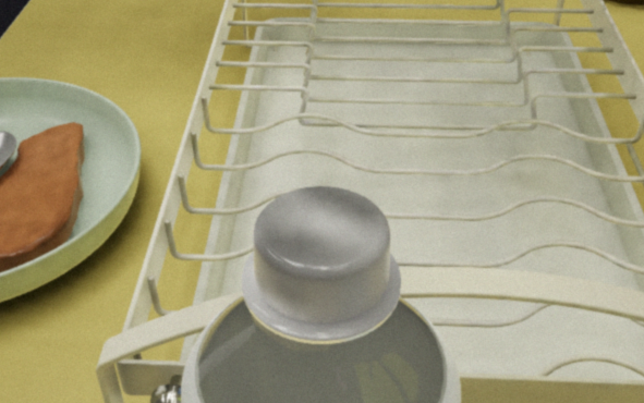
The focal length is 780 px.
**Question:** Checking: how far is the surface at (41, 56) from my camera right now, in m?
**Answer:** Approx. 0.613 meters.

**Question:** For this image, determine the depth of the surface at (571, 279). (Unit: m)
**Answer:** Approx. 0.236 meters.

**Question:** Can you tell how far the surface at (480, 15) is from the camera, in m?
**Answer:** Approx. 0.669 meters.

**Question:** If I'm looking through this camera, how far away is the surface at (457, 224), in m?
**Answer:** Approx. 0.444 meters.

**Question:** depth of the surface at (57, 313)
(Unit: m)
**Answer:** Approx. 0.401 meters.

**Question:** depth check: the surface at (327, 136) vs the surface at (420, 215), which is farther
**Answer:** The surface at (327, 136).

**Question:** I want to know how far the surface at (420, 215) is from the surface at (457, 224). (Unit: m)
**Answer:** Approx. 0.078 meters.

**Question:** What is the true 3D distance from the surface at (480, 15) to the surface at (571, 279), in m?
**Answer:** Approx. 0.473 meters.

